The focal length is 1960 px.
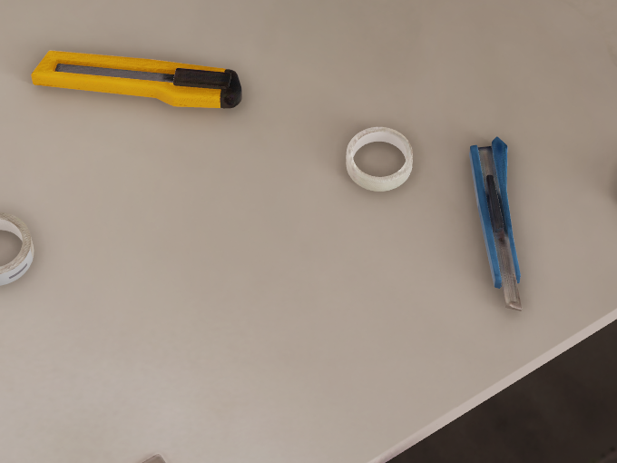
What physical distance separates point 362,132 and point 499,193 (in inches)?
4.09

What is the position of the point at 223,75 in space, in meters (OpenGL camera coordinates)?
(-0.059, 0.108, -1.362)

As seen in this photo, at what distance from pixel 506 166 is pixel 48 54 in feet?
1.086

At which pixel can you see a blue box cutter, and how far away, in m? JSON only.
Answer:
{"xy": [485, 170], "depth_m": 1.330}

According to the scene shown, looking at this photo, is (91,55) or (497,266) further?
(91,55)

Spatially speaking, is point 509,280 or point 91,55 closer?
point 509,280

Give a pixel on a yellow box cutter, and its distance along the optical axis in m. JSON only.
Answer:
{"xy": [90, 76], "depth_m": 1.367}

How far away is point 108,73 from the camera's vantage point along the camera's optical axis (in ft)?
4.512

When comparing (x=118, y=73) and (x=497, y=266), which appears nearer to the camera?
(x=497, y=266)

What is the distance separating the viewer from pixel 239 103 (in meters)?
1.368

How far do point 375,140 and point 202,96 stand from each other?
4.85 inches

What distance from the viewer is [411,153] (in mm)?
1334

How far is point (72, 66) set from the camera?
1.378 meters

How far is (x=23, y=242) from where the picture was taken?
51.06 inches

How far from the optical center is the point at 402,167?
4.359ft

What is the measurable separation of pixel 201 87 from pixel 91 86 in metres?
0.079

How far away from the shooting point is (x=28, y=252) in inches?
50.91

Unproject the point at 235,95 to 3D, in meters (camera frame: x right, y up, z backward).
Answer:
(-0.051, 0.094, -1.358)

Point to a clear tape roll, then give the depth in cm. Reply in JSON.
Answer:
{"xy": [369, 134], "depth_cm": 134.5}

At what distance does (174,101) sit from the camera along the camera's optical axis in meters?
1.363
